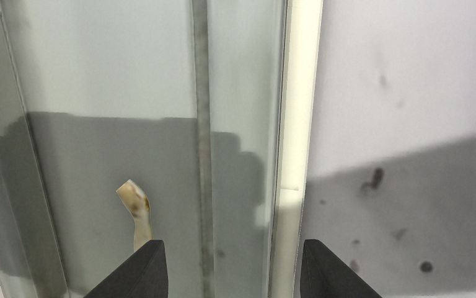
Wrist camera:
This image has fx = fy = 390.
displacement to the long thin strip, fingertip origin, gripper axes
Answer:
The move that takes the tool tip to the long thin strip, in its own frame, is 0.8 inches right, 0.3 inches up and 2.1 inches forward.
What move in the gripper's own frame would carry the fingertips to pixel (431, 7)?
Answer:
Expressed in the hand's own frame, the displacement to pixel (431, 7) is 2.3 inches right, 1.7 inches up and 2.3 inches forward.
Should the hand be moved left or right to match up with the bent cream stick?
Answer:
To reach the bent cream stick, the hand has to go left.
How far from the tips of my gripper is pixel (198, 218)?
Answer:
The distance from the fingertips to pixel (198, 218) is 3.3 inches.
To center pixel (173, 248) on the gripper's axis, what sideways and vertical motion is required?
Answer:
In the gripper's frame, pointing the fingers straight at pixel (173, 248) calls for a shift of 1.1 inches left and 2.4 inches down.
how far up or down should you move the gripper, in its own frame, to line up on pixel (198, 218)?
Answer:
In gripper coordinates, the vertical correction needed to align with pixel (198, 218) is 1.7 inches down.
